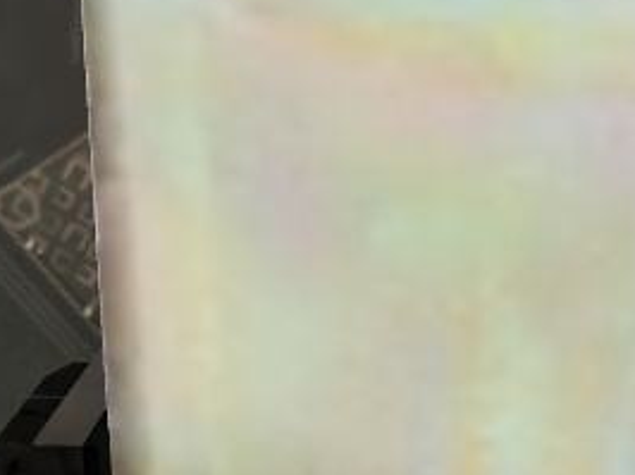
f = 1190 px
Question: Less than 19 centimeters from the camera: is that where the spot at column 454, row 266 is?
Answer: yes

Question: From where this photo was taken, how far away is the spot at column 426, row 32? Give it in cm. Answer in a sentence.
Answer: The spot at column 426, row 32 sits about 11 centimeters away.

Question: Please report the distance between the lens and the spot at column 569, row 56. Give it in cm. Tell me briefly.
Answer: Somewhere near 11 centimeters.

Question: Determine the distance from the spot at column 218, row 103 to the spot at column 426, row 32. Give it in cm. Tell me briefly.
Answer: About 2 centimeters, straight-line.

Question: If you measured straight from the spot at column 454, row 266 to the spot at column 146, row 192 with a ruler, what would you get? Give it in cm. Answer in a sentence.
Answer: It comes to 3 centimeters.

